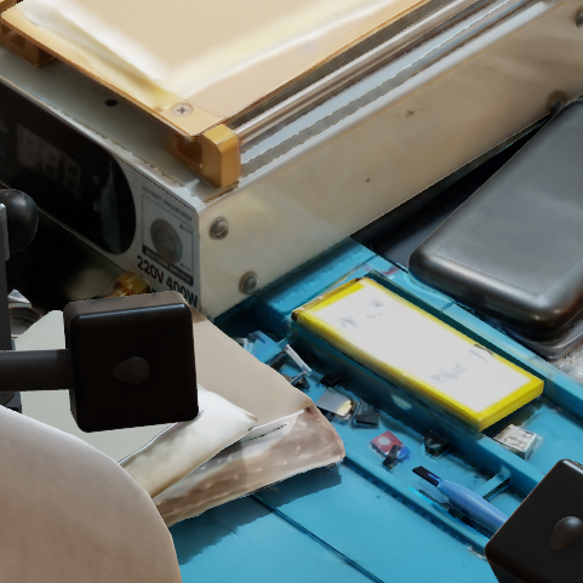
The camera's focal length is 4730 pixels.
(1) What's the camera depth reading for pixel (347, 563)? Tell me briefly.
Solution: Depth: 175 cm.
(2) What's the z-distance of pixel (429, 359) from the camera? Tell me briefly.
Solution: Maybe 181 cm.
(3) In this photo, does pixel (56, 213) lie less than 400 cm from the point the shot was taken from?
Solution: Yes.
(4) What's the depth to the screen separator machine @ (212, 39)? Answer in a sentence.
Solution: The screen separator machine @ (212, 39) sits about 184 cm away.
